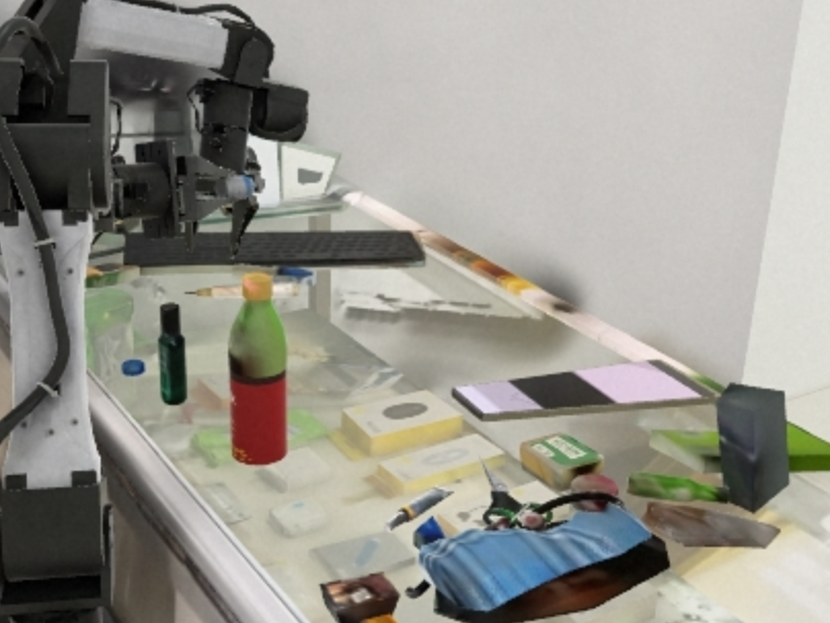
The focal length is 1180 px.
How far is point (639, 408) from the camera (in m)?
1.327
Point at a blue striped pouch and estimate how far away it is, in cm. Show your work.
Pixel: (522, 560)
Endpoints: (433, 603), (646, 527)
Span in pixels = sqrt((646 - 433)^2 + (603 - 527)^2) = 226 px
Physical span ≈ 20.2 cm
Depth = focal length * physical span / span in pixels = 1180 * 20.2 / 226 = 105.5 cm
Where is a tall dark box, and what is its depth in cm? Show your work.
Pixel: (750, 475)
Endpoints: (749, 386), (759, 509)
Span in pixels = sqrt((759 - 749)^2 + (509 - 386)^2) = 123 px
Physical span ≈ 11.9 cm
Depth = focal length * physical span / span in pixels = 1180 * 11.9 / 123 = 114.2 cm
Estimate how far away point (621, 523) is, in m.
1.034
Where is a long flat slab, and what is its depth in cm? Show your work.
Pixel: (639, 385)
Endpoints: (456, 400), (698, 380)
Span in pixels = sqrt((698 - 456)^2 + (400 - 380)^2) = 243 px
Physical span ≈ 29.3 cm
Depth = focal length * physical span / span in pixels = 1180 * 29.3 / 243 = 142.3 cm
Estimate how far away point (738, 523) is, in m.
1.091
